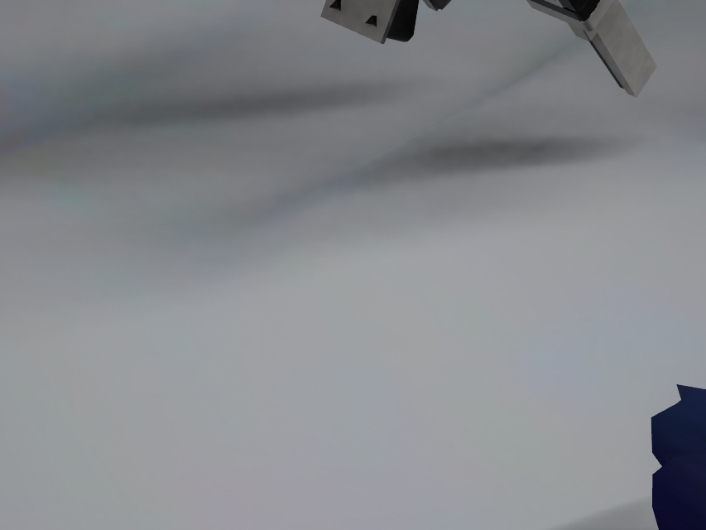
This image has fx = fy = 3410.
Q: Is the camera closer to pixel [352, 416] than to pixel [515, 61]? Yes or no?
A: yes
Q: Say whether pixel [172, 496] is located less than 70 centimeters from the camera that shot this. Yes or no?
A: no
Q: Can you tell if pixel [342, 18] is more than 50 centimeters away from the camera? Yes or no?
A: yes
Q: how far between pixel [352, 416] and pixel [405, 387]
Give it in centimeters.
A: about 2.0 centimeters
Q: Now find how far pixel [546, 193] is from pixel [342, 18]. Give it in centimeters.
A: about 11.3 centimeters
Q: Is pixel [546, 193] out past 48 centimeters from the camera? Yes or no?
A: yes
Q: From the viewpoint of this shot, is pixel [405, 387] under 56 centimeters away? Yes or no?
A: no
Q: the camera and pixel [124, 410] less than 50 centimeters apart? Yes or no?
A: no
